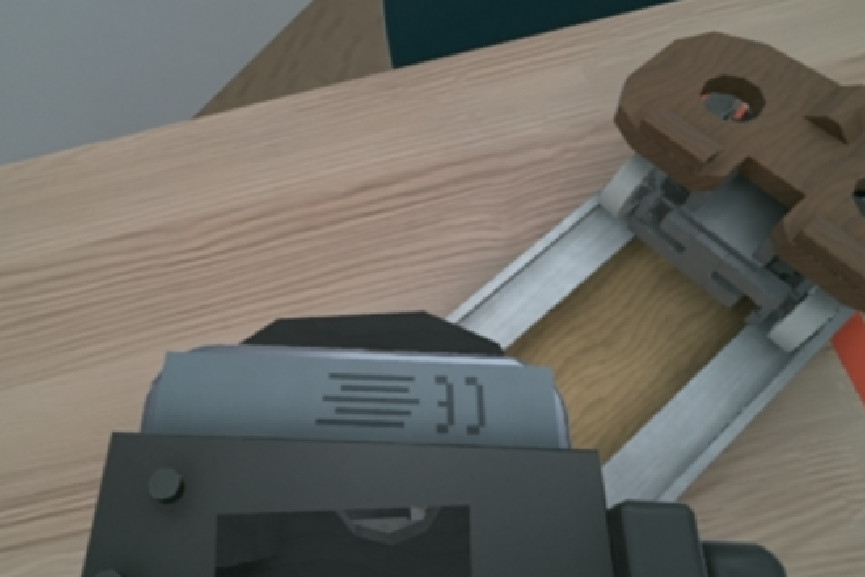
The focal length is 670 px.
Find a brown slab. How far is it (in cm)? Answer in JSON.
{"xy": [789, 197], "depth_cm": 26.1}
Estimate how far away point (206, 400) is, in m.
0.065
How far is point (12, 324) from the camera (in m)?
0.361
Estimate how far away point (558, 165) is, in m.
0.367
